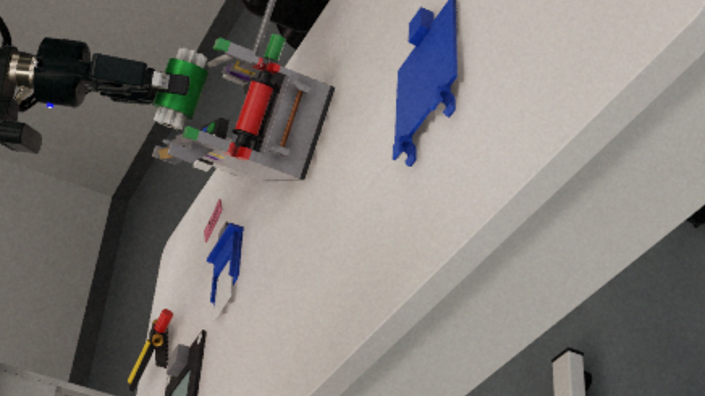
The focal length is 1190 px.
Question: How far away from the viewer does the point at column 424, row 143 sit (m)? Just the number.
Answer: 1.06

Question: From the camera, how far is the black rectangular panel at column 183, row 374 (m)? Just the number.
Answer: 1.52

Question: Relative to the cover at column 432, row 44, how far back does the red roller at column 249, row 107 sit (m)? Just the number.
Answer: 0.23

